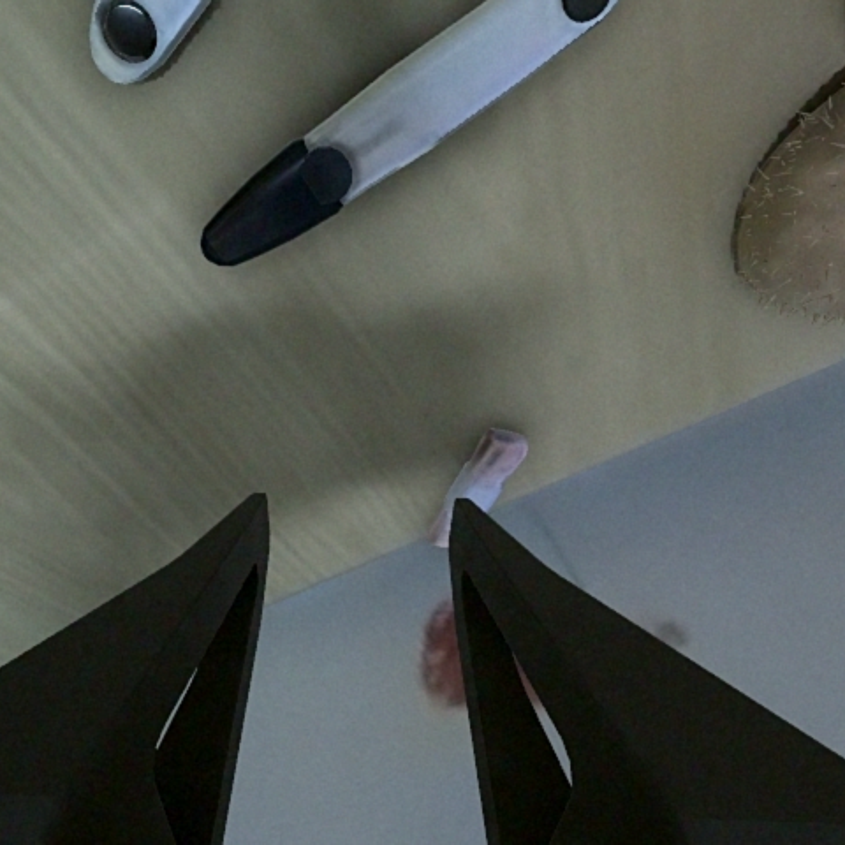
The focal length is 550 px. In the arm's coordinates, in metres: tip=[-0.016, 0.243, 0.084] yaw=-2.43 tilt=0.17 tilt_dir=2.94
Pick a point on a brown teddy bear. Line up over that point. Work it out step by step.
Brown teddy bear: pixel (808, 210)
Going straight down, the gripper lands at: (336, 338)
Offset right in the picture ≈ 0.118 m
Offset up in the picture ≈ 0.045 m
Picture right, in the arm's axes = (cos(yaw), sin(yaw)) = (cos(-2.43), sin(-2.43)) = (-0.757, -0.653)
Picture up, in the arm's axes = (-sin(yaw), cos(yaw)) = (0.653, -0.757)
Move = offset right × picture right + offset up × picture up = 0.118 × (-0.757, -0.653) + 0.045 × (0.653, -0.757) = (-0.060, -0.111) m
New position = tip + move = (-0.016, 0.243) + (-0.060, -0.111) = (-0.076, 0.132) m
Distance to move = √((-0.060)² + (-0.111)²) = 0.126 m
Lined up before moving (within 0.02 m)? 0.126 ≥ 0.02, so no
